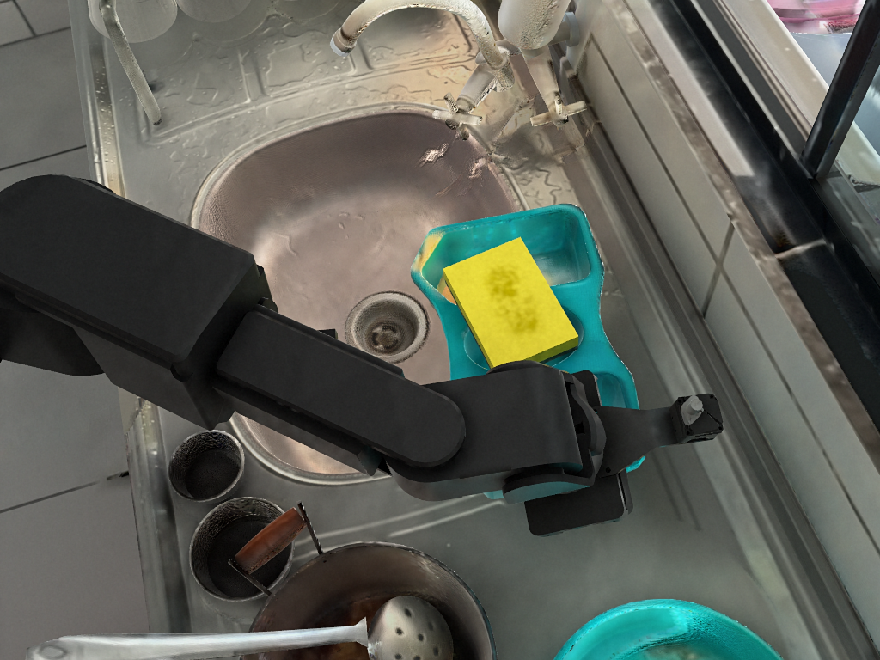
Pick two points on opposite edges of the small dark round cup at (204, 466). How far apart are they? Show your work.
True size ≈ 6.6 cm
Edges: (168, 466), (243, 466)
Size in pixels = 243 - 168 = 75 px
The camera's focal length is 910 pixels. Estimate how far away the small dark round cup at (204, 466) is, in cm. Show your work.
Depth = focal length × true size / size in pixels = 910 × 6.6 / 75 = 80.1 cm
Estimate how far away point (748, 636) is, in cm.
65.7
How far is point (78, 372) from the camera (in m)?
0.602
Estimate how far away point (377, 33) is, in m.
1.054
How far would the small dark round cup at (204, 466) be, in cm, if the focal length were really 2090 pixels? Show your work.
Depth = focal length × true size / size in pixels = 2090 × 6.6 / 75 = 183.9 cm
